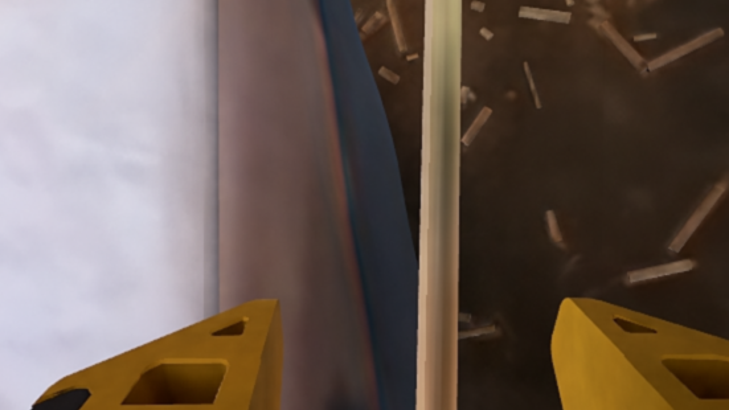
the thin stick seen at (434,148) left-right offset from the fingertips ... 0.5 cm to the right
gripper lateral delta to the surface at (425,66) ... 0.4 cm to the right
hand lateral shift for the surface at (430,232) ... 0.4 cm to the right
